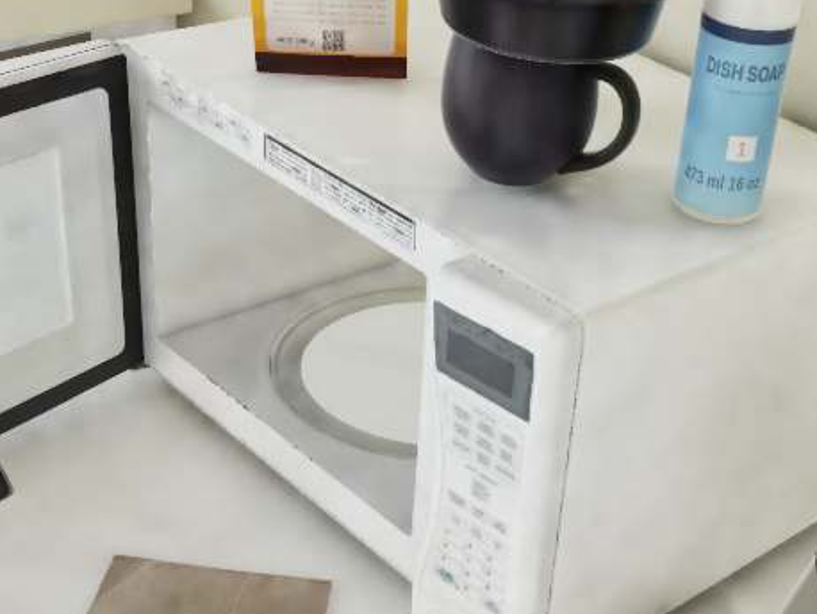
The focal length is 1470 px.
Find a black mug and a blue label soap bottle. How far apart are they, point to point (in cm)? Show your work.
Black mug: at (512, 134), depth ≈ 94.8 cm
Blue label soap bottle: at (707, 179), depth ≈ 96.1 cm
Gap across the image ≈ 13.0 cm
Depth gap = 96.1 - 94.8 = 1.3 cm
Total distance = √(gap across the image² + depth gap²) = √(13.0² + 1.3²) = 13.1 cm
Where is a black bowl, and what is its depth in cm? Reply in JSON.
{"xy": [543, 15], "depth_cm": 86.5}
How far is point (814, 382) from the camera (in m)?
1.087
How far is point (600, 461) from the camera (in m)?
0.928
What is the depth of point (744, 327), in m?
0.979
